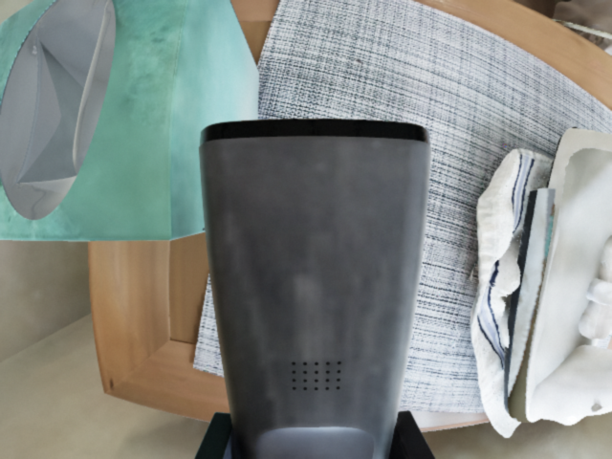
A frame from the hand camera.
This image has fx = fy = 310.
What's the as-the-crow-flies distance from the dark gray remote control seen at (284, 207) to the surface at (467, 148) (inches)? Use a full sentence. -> Between the dark gray remote control seen at (284, 207) and the surface at (467, 148), the distance is 7.8 inches.
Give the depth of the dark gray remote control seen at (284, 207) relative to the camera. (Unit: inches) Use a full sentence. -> The range from the camera to the dark gray remote control seen at (284, 207) is 2.3 inches.
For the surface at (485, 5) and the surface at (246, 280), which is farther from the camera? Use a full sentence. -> Of the surface at (485, 5) and the surface at (246, 280), the camera is farther from the surface at (485, 5).
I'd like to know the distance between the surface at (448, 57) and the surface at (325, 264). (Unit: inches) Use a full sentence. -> The distance separating the surface at (448, 57) and the surface at (325, 264) is roughly 8.8 inches.
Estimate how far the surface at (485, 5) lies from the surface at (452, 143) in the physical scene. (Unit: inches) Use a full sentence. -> A straight line from the surface at (452, 143) to the surface at (485, 5) would be 5.9 inches long.
